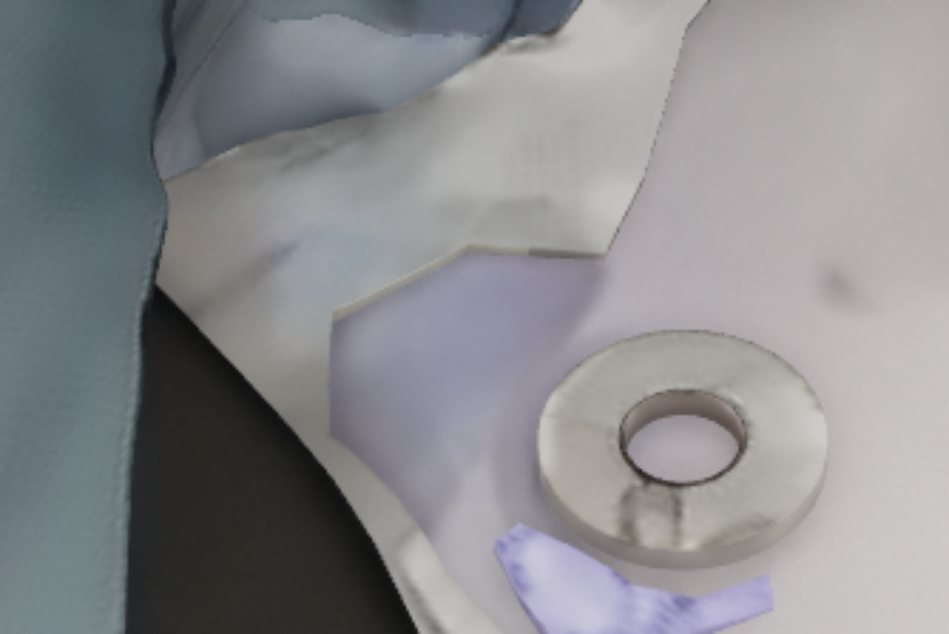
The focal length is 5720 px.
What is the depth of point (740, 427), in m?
1.82
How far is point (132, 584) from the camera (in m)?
1.60
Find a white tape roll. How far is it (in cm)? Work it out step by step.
Pixel: (581, 490)
Opposite edges: (537, 450), (826, 450)
Span in pixels = 826 − 537 = 289 px
Actual span ≈ 9.2 cm
Distance from the camera = focal length × actual span ÷ span in pixels = 5720 × 9.2 ÷ 289 = 182.1 cm
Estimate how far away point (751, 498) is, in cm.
180.1
